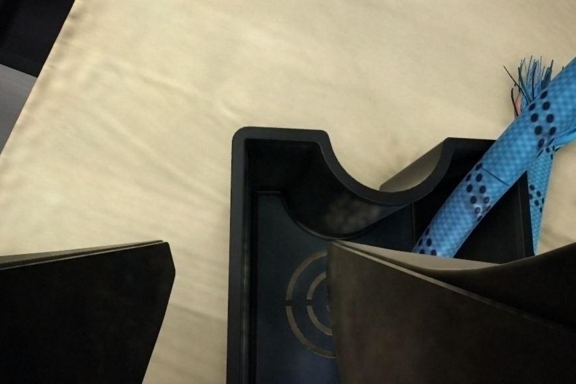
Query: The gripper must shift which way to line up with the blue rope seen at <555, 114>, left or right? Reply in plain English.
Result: The lateral correction needed for the blue rope seen at <555, 114> is to the right.
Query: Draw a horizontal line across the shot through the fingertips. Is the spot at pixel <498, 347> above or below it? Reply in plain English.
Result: The spot at pixel <498, 347> appears below the fingertips in the shot.
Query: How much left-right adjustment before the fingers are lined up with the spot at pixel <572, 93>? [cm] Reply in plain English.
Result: The lateral move that lines the hand up with the spot at pixel <572, 93> is 8.8 cm to the right.
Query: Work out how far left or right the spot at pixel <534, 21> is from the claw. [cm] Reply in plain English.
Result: Measured left/right from the fingertips, the spot at pixel <534, 21> sits 13.7 cm to the right.
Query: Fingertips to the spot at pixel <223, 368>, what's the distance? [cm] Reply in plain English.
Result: The spot at pixel <223, 368> sits 8.6 cm from the gripper's fingertips.
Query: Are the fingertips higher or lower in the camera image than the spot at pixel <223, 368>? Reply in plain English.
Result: The fingertips are higher in the camera image.
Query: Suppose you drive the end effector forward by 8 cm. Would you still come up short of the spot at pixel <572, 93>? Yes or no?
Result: no
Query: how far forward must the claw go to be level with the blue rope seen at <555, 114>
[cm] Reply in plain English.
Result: The blue rope seen at <555, 114> lies ahead of the gripper tips, along the gripper axis, by 3.5 cm.
